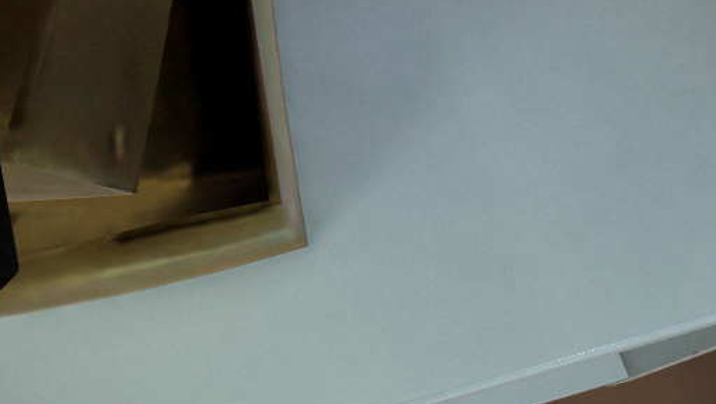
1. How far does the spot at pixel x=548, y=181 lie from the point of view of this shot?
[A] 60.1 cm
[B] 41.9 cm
B
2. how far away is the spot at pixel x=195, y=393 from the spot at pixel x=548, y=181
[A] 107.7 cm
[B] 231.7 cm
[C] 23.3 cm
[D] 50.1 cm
C
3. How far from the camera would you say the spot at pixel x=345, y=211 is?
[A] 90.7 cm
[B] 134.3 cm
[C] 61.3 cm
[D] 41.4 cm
D
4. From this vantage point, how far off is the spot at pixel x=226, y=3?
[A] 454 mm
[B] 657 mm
A
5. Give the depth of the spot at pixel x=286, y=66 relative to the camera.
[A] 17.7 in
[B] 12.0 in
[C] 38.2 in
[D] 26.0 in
A
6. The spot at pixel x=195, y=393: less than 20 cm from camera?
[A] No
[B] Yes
A
